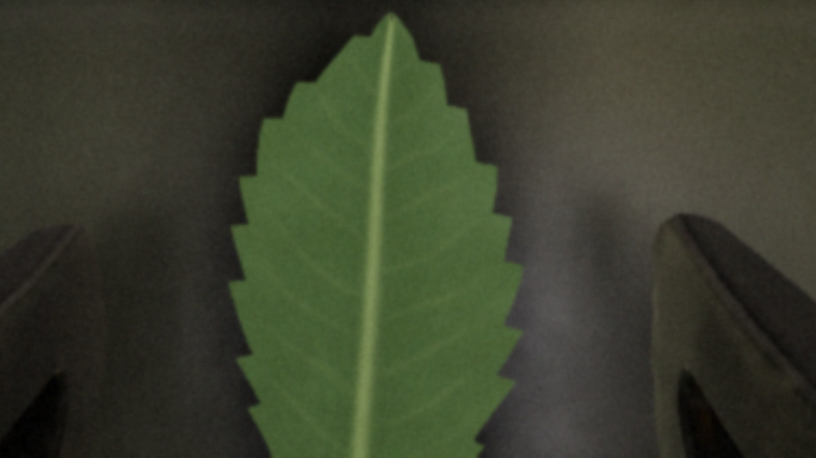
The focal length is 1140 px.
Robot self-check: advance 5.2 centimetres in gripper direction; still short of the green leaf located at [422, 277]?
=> nope
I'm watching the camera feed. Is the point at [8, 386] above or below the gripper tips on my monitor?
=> The point at [8, 386] appears below the gripper tips in the picture.
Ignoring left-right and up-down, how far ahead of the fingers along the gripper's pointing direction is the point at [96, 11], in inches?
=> The forward offset of the point at [96, 11] from the gripper's fingertips along the tool axis is 2.1 inches.
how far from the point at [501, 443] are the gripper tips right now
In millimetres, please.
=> From the fingertips, the distance to the point at [501, 443] comes to 49 millimetres.
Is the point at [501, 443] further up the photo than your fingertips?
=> Nope.
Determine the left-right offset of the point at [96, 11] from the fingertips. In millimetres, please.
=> The lateral offset of the point at [96, 11] from the gripper fingertips is 40 millimetres to the left.
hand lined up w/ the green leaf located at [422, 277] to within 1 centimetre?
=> nope
